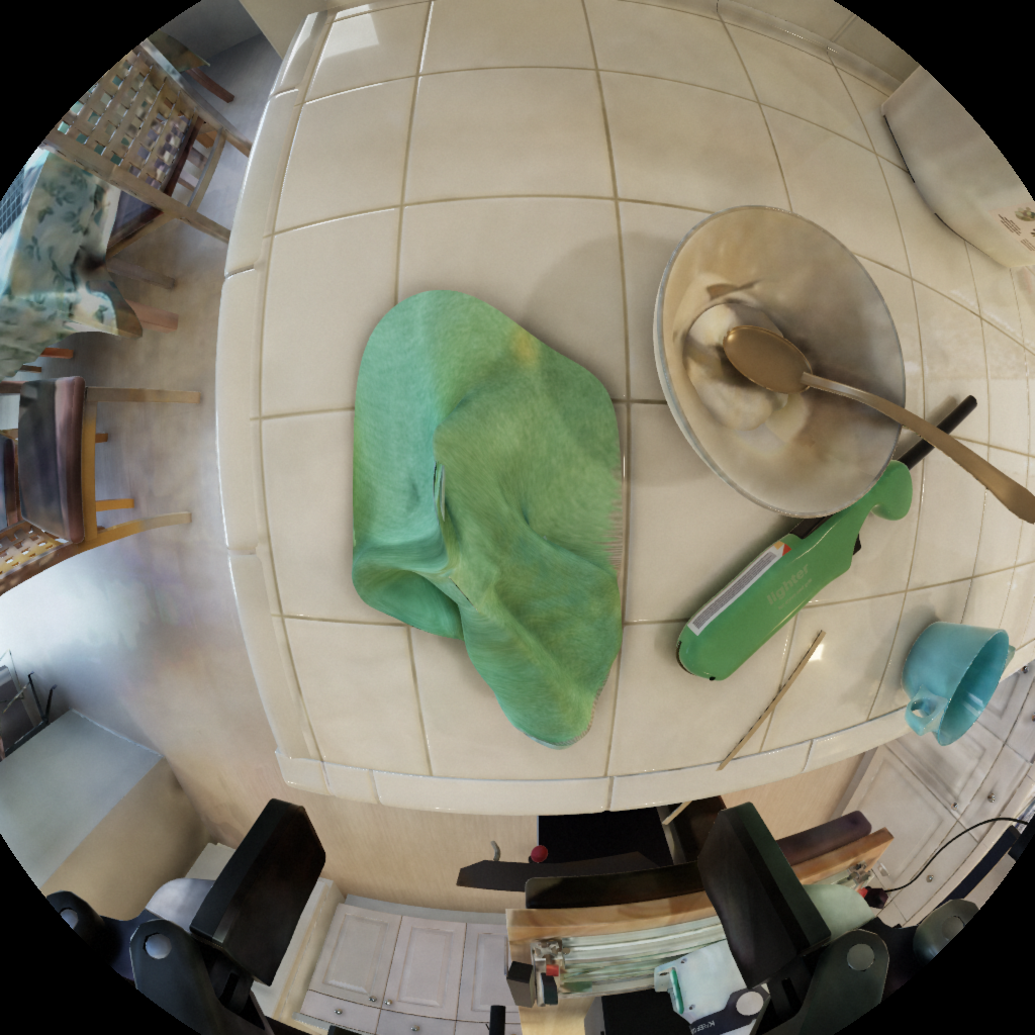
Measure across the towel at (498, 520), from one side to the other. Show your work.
Real span ~ 12.9 cm
Edge pixels: (353, 520), (622, 520)
Span in the image = 622 - 353 = 269 px
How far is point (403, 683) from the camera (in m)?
0.22
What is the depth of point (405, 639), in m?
0.21
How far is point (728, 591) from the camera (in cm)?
19.1
